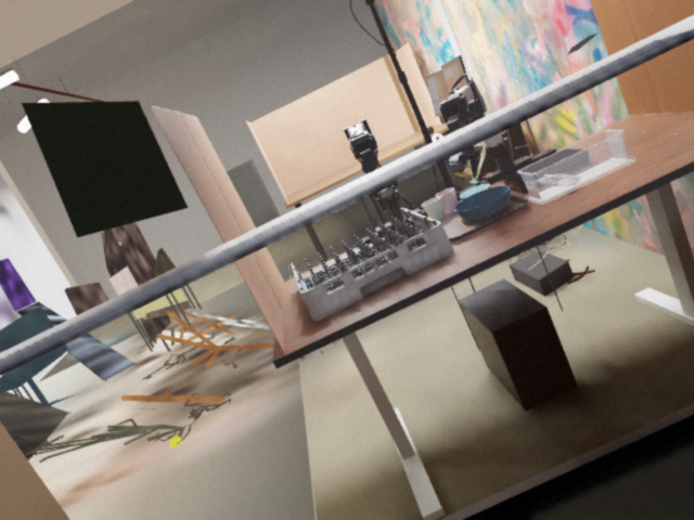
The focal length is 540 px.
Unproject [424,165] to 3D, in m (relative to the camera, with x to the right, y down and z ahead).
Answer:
(0.180, -0.223, 1.276)

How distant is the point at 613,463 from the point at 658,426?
17.5cm

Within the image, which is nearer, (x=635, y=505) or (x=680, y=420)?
(x=635, y=505)

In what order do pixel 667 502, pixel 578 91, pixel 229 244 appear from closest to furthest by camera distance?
pixel 578 91 < pixel 229 244 < pixel 667 502

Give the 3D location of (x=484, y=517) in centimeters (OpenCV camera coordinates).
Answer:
(41.3, 77.8, 165.7)

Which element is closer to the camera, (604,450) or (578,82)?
(578,82)

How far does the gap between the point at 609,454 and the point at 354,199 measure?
1121 millimetres

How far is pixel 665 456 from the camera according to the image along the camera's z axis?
5.352 feet

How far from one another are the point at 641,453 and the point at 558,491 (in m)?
0.27

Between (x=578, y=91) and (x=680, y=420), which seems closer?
(x=578, y=91)

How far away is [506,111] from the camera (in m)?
1.36

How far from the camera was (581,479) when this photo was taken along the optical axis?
1662 millimetres

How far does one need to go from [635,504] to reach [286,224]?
1.23 metres

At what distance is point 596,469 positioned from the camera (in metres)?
1.66

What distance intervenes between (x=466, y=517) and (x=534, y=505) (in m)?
0.21

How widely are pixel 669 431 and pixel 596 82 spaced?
1.07m

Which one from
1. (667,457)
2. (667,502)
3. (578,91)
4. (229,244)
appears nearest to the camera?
(578,91)

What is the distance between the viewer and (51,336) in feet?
4.29

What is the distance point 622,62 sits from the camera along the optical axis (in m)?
1.25

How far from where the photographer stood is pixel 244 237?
138.1 cm

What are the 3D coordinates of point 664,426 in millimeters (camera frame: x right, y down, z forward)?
(942, 495, 1657)

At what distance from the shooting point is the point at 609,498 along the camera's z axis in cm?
157.8

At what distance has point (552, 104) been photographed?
49.50 inches
